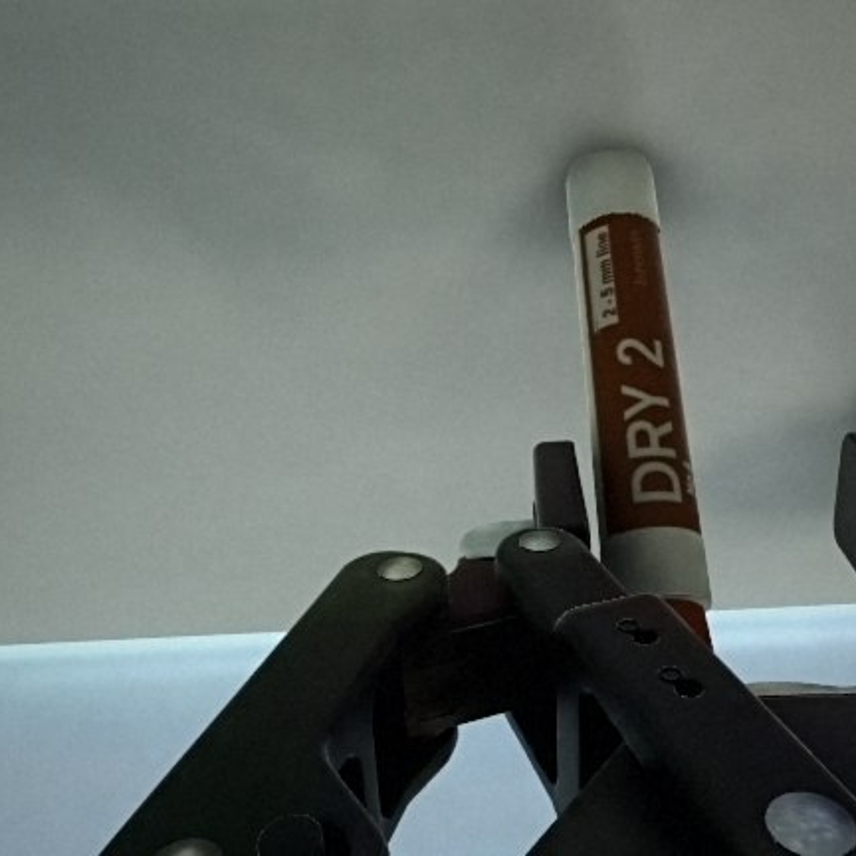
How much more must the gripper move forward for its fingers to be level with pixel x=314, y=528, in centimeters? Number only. 16
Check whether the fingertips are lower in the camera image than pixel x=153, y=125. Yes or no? Yes.
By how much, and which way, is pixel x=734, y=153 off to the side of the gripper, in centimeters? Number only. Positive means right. +1
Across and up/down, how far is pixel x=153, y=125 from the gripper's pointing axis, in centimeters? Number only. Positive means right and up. -10, +6
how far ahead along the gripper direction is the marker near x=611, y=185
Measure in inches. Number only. 1
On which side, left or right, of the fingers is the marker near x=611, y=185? left
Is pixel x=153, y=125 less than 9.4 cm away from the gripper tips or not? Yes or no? No.
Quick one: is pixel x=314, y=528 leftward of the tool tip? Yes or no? Yes.
